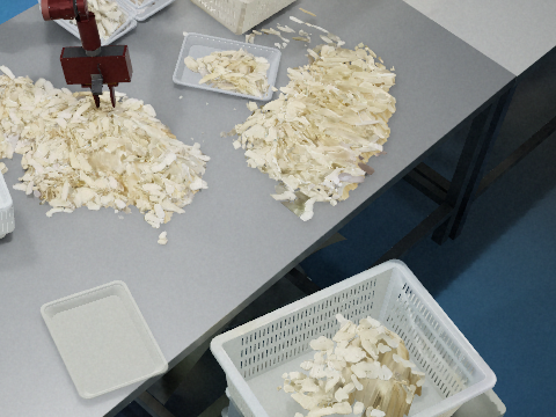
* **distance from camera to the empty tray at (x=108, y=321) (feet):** 9.3
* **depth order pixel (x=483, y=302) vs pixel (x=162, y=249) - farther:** pixel (x=483, y=302)
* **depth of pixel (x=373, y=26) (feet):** 11.9
